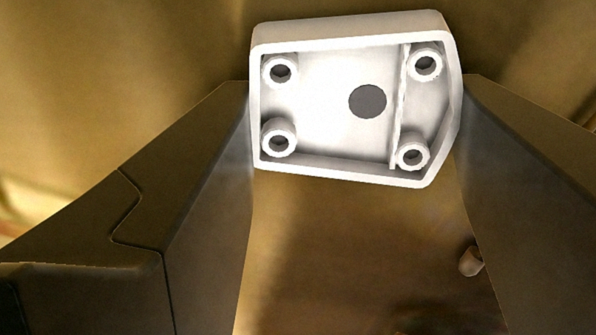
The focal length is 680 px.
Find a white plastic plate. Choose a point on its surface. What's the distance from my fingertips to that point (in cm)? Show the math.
Where the fingertips would meet: pixel (340, 108), depth ≈ 11.1 cm
White plastic plate: pixel (368, 94), depth ≈ 10.4 cm
Forward = object depth - fingertip depth = 10.4 - 11.1 = -0.7 cm
Right of the fingertips ≈ 0.4 cm
Down from the fingertips ≈ -0.2 cm
Distance = √(forward² + right² + down²) = √((-0.7)² + 0.4² + (-0.2)²) = 0.8 cm
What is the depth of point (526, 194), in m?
0.081
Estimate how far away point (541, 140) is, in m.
0.081
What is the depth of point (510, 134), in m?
0.084
